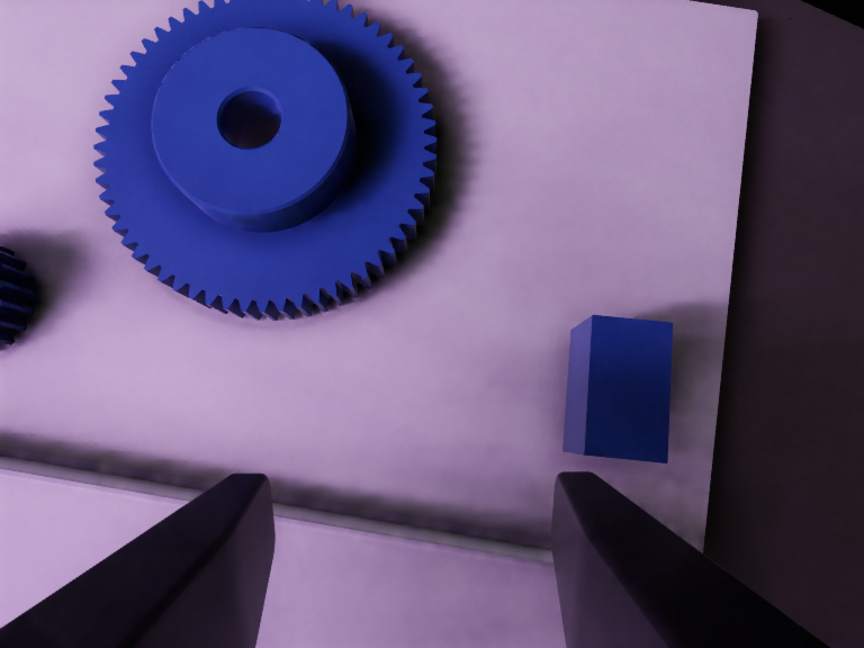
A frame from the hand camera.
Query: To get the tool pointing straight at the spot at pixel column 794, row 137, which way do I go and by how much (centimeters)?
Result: That's 7.7 cm to the right and 3.6 cm up.
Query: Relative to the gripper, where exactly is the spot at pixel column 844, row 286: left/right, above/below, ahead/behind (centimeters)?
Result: It needs 8.5 cm to the right, 0.8 cm up and 6.3 cm forward.
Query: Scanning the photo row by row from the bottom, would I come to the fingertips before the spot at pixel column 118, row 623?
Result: No.
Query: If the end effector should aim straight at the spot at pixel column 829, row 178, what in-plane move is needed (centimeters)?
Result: 8.4 cm to the right and 2.8 cm up.
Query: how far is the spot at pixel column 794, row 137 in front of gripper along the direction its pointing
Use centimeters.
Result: Estimated 7.8 cm.
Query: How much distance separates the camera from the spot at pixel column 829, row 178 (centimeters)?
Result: 14.0 cm or so.
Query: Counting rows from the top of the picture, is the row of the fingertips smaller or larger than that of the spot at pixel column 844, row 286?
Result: The row number is larger for the fingertips.
